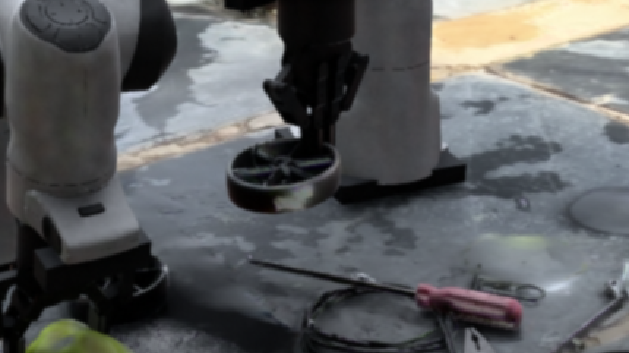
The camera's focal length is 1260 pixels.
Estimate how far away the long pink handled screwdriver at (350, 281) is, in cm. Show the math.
Actual span ≈ 29.0 cm
Opposite edges: (249, 261), (521, 316)
Span in the image = √((521 − 249)² + (316 − 261)²) = 278 px
Distance from the camera = focal length × actual span / span in the image = 1260 × 29.0 / 278 = 131.4 cm
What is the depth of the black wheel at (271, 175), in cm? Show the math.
Actual span ≈ 10.7 cm
Opposite edges: (227, 175), (340, 175)
Span in the image = 340 − 227 = 113 px
Distance from the camera = focal length × actual span / span in the image = 1260 × 10.7 / 113 = 119.3 cm
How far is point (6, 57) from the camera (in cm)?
97.1
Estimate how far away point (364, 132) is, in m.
1.506
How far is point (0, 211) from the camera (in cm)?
133.2
